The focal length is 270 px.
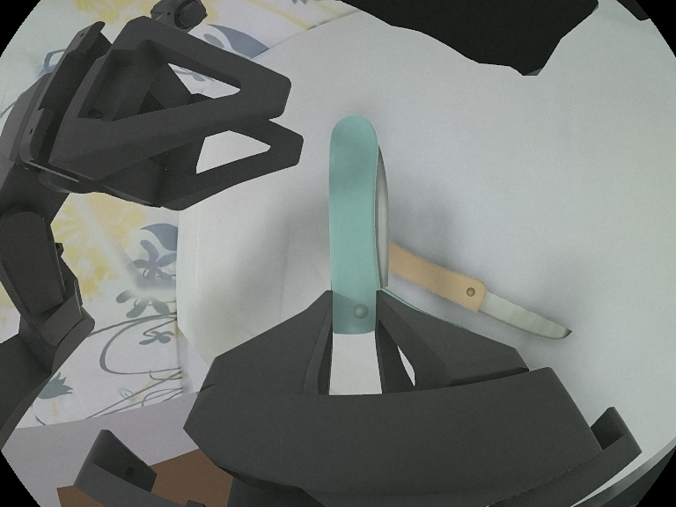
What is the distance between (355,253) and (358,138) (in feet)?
0.169

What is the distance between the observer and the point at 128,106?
0.216 ft

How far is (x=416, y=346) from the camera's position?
0.195 ft

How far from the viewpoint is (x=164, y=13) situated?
0.087 metres

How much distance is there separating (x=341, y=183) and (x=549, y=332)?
6.71 inches

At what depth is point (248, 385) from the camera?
0.129ft

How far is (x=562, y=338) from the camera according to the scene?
0.440 ft

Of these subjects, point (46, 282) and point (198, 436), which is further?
point (46, 282)

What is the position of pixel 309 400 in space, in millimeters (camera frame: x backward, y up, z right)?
(-38, -23, -4)

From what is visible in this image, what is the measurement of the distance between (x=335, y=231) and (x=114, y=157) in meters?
0.091

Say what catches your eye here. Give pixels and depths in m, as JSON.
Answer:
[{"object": "tan folding knife", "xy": [522, 319], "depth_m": 0.154}, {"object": "green folding knife", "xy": [351, 241], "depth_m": 0.114}]

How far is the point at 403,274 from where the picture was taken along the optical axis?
20.9 cm

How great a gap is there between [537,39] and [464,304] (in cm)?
19.2

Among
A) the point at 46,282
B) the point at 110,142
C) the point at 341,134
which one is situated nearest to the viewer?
the point at 110,142

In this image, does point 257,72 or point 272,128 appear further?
point 272,128

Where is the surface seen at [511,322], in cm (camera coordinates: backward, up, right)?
(-15.9, -4.9, 12.3)

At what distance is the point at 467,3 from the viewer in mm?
13

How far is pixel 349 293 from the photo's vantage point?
114mm
